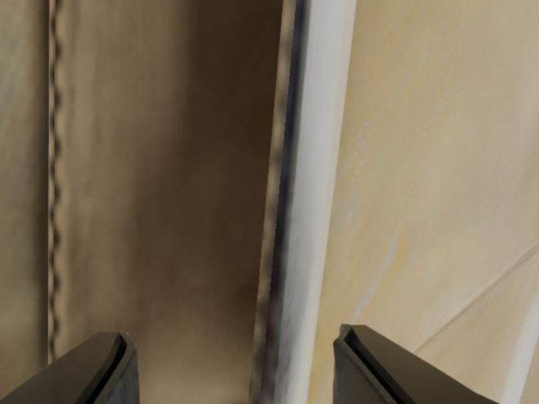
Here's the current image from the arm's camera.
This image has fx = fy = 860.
- fingertip approach distance the point at x=455, y=164: 11.9 cm
- hand lateral shift for the point at x=455, y=164: 6.1 cm to the right
